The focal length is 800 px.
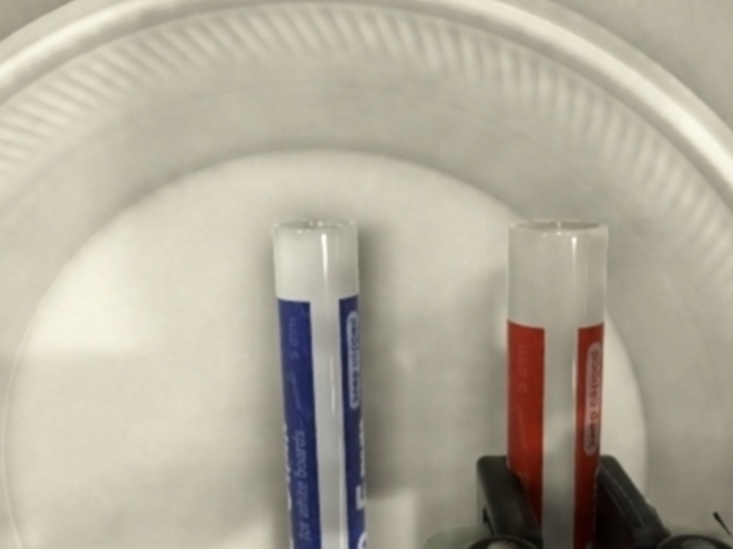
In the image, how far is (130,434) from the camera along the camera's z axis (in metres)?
0.188

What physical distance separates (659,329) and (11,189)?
0.462 ft

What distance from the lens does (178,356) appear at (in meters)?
0.185

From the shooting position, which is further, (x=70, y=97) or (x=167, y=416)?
(x=167, y=416)

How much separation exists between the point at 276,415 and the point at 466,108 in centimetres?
8.3

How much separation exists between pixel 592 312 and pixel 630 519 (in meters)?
0.036

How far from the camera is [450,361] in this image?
18.4 centimetres

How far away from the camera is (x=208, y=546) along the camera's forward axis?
0.632ft

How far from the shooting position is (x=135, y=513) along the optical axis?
0.192m

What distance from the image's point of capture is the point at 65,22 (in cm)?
14.9

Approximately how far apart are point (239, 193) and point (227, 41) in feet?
0.121

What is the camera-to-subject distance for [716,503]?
17.6cm

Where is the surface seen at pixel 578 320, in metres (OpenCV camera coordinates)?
(0.038, 0.008, 0.141)

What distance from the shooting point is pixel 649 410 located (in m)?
0.184

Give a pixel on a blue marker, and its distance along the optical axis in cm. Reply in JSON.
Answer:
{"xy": [336, 475], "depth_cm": 17.1}

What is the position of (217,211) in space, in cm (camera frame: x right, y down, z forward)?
(-3.4, -1.4, 18.0)

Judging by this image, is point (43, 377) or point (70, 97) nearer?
point (70, 97)
